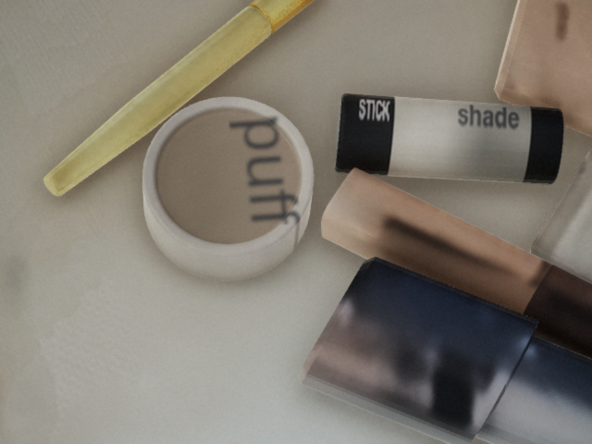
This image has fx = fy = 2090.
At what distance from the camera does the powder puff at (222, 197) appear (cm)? 57.1 cm
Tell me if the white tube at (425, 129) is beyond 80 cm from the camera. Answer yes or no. no
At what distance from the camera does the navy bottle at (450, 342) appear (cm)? 54.3 cm
